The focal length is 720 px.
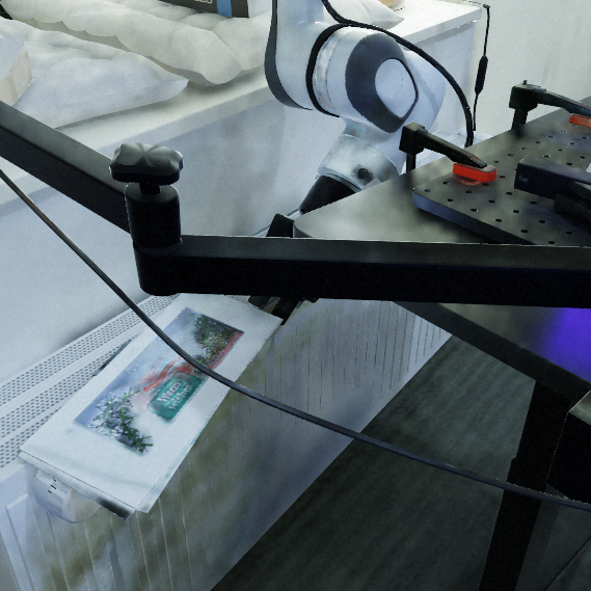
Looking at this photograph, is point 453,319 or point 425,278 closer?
point 425,278

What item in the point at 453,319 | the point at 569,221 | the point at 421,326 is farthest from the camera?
the point at 421,326

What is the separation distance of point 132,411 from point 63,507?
11.1 centimetres

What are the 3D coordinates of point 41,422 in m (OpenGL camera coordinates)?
(-0.243, -0.121, -0.692)

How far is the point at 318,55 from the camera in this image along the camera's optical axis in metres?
0.790

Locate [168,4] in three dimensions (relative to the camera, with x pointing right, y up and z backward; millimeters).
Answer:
(-182, 419, -1048)

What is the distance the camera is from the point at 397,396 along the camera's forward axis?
1549mm

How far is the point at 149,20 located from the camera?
3.049 ft

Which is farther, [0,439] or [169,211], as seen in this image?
[0,439]

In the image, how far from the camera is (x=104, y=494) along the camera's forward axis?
627 mm

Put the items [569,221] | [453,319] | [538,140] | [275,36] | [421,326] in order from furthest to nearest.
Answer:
[421,326], [275,36], [538,140], [569,221], [453,319]

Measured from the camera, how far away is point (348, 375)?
116.2cm

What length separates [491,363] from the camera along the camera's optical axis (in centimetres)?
165.2

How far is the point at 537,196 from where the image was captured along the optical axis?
2.059 feet

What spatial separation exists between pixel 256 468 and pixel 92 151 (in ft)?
2.287

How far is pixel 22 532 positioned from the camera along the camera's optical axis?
2.181ft

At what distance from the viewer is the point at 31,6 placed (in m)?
1.040

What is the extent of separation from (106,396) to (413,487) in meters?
0.788

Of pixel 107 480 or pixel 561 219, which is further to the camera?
pixel 107 480

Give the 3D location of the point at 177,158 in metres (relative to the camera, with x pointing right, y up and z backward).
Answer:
(-0.055, 0.064, -0.339)

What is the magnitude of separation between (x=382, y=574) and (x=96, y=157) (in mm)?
987

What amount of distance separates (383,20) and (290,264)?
0.879m

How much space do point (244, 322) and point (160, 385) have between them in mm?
140
